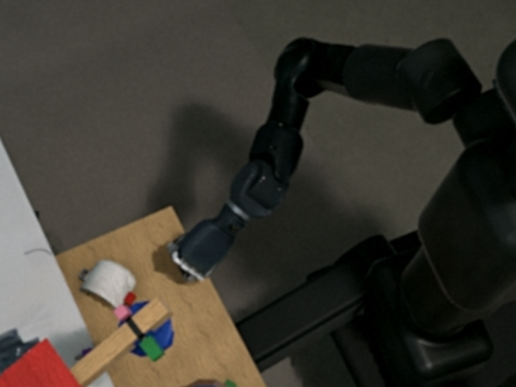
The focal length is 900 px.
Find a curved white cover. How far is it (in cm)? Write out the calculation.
Pixel: (113, 286)
Edges: (101, 297), (118, 264)
Span in pixels = sqrt((118 - 101)^2 + (297 - 264)^2) = 37 px
Physical span: about 6.6 cm
Depth = focal length * physical span / span in pixels = 900 * 6.6 / 37 = 160.5 cm
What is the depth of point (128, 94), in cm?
255.9
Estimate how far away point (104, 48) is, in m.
2.62
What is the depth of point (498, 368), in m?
1.80
